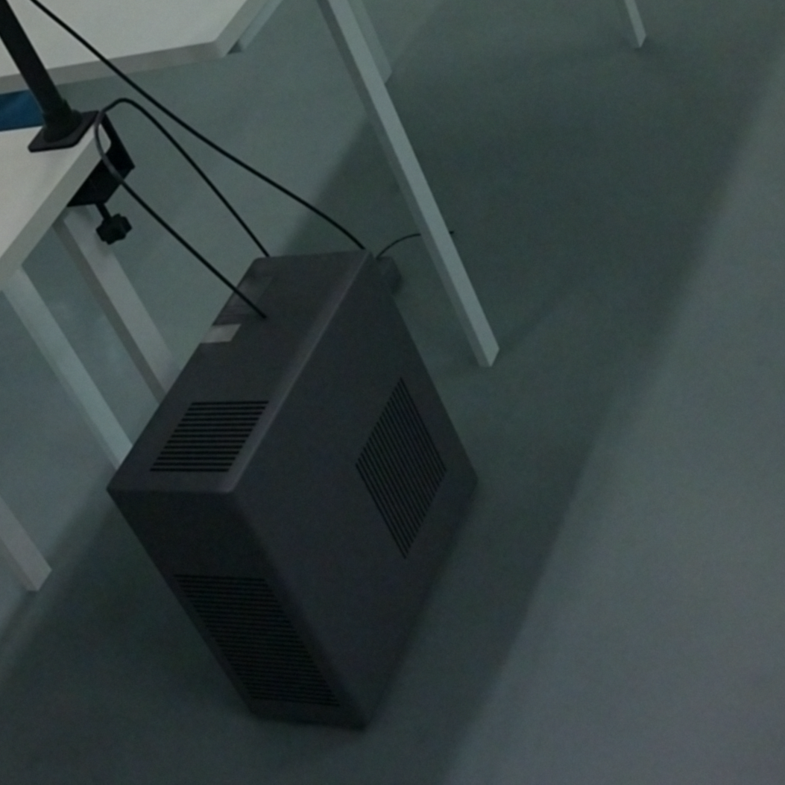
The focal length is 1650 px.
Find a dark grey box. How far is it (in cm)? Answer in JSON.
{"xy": [251, 511], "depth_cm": 180.5}
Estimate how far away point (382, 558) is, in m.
2.034
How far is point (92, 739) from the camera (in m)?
2.181
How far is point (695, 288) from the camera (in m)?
2.428
